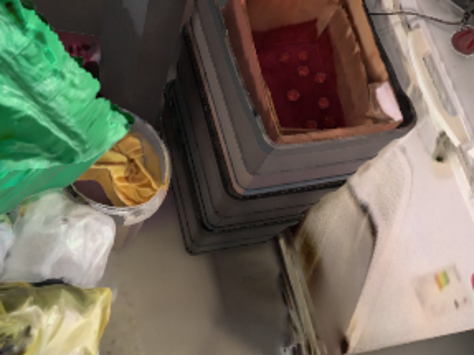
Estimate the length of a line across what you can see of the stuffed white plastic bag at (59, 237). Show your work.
Real size: about 24.1 cm
Edge pixels: (11, 235), (113, 240)
Apparent size = sqrt((113 - 11)^2 + (240 - 235)^2) = 102 px
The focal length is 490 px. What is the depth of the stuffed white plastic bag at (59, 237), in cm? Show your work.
Depth = focal length * real size / apparent size = 490 * 24.1 / 102 = 115.8 cm
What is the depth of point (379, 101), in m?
1.097
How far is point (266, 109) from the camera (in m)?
1.039
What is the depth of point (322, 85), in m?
1.312
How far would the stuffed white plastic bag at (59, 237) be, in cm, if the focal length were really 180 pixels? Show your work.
Depth = focal length * real size / apparent size = 180 * 24.1 / 102 = 42.5 cm
